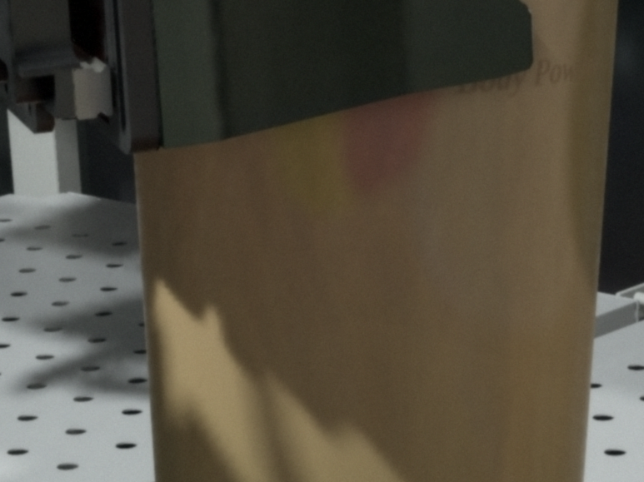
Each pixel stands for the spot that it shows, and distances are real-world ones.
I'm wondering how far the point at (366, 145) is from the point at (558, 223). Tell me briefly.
approx 4.6 centimeters

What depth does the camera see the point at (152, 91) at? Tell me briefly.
Roughly 48.4 centimeters from the viewpoint.

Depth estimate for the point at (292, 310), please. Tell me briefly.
The point at (292, 310) sits about 53.7 centimeters away.

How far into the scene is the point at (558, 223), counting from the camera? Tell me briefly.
Roughly 55.0 centimeters.

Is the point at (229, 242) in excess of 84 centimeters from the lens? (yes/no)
No.

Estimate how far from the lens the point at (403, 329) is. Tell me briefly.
54.1 centimeters from the camera.

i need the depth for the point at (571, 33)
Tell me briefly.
54.0 centimeters.

